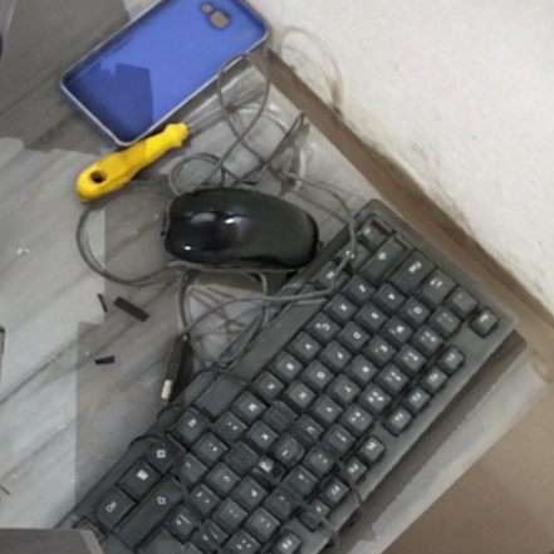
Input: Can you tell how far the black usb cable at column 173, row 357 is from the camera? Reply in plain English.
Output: Depth: 107.6 cm.
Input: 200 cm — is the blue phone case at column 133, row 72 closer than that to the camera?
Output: Yes
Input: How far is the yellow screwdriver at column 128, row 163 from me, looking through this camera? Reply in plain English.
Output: It's about 112.5 cm away.
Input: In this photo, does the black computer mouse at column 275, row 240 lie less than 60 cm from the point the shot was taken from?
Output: No
